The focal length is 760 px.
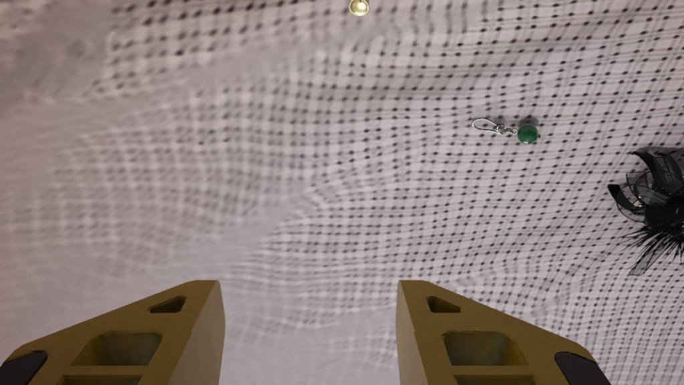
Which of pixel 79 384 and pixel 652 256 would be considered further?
pixel 652 256

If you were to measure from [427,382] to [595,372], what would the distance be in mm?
24

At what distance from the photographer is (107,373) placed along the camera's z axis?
0.11m

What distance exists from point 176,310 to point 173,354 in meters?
0.02

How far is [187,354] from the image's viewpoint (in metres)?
0.12

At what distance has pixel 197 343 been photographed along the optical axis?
0.12 meters

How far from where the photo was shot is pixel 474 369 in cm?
10.8

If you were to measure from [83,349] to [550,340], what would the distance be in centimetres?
7.0

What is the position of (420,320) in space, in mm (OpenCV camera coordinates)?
(13, 20, 122)

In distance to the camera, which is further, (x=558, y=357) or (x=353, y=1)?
(x=353, y=1)

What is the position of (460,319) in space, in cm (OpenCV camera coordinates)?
(1.9, 2.0, 12.3)

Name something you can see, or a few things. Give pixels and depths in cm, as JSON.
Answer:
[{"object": "green bead earring", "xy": [525, 138], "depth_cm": 35.8}]

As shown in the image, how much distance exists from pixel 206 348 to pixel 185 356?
0.63 inches

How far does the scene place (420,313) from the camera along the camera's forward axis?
0.407 ft

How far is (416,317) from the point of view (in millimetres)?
123

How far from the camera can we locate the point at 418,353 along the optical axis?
11.3 cm

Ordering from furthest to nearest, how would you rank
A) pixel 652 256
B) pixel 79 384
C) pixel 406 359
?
pixel 652 256, pixel 406 359, pixel 79 384

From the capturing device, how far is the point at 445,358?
111 millimetres
